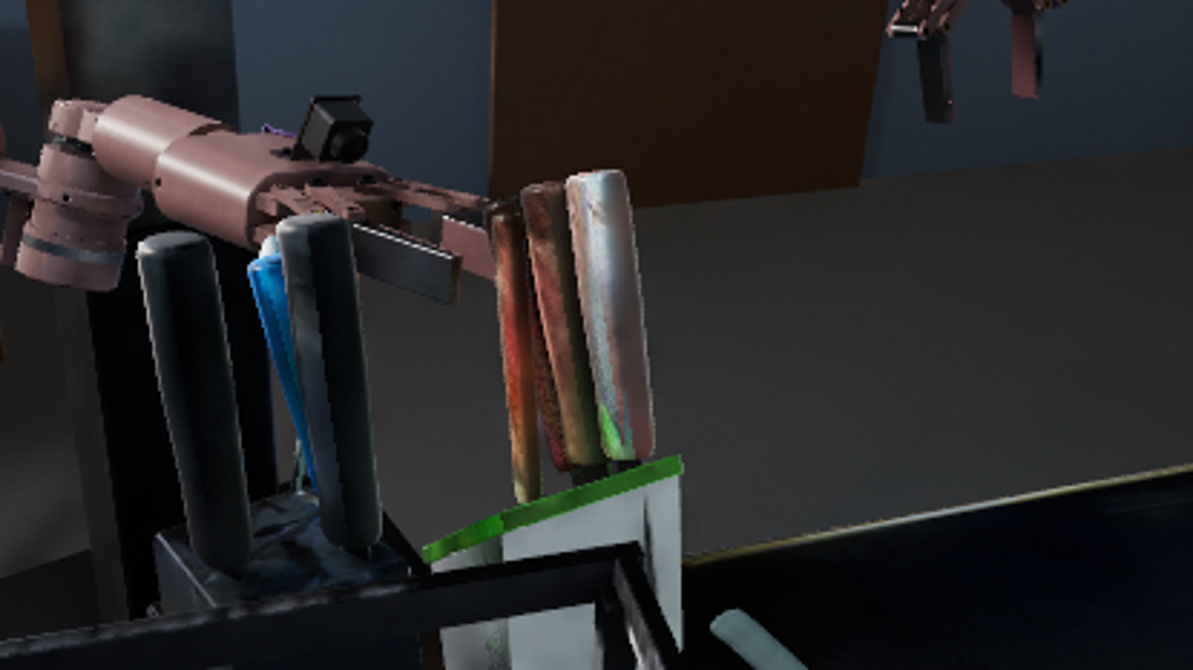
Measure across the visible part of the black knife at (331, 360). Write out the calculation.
Physical size ~ 11.5 cm
Opposite edges: (310, 213), (361, 557)
Apparent size = sqrt((361 - 310)**2 + (557 - 213)**2) = 348 px
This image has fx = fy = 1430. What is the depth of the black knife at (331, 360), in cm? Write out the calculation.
Distance from the camera = focal length * physical size / apparent size = 1430 * 11.5 / 348 = 47.3 cm
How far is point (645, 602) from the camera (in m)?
0.343
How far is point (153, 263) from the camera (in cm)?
44.0
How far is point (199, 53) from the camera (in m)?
1.049
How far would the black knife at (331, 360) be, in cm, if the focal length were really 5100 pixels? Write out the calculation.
Distance from the camera = focal length * physical size / apparent size = 5100 * 11.5 / 348 = 168.5 cm
